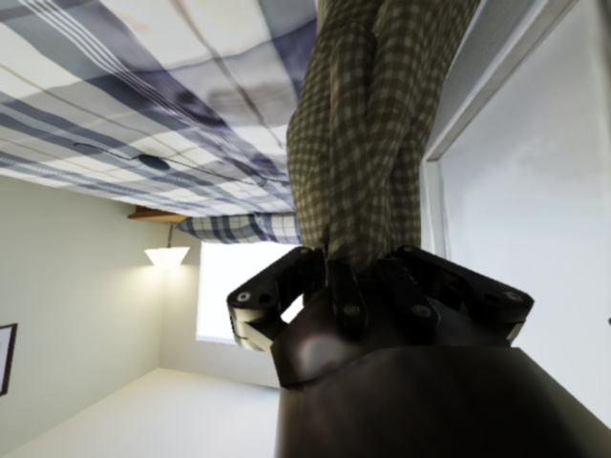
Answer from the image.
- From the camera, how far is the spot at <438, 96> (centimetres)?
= 14.4
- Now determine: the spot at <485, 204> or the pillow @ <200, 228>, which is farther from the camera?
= pillow @ <200, 228>
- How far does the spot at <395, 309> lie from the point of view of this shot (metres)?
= 0.079
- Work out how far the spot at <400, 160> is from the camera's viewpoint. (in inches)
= 5.5
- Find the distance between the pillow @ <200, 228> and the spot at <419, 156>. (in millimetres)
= 1567
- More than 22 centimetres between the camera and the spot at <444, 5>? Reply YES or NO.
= NO
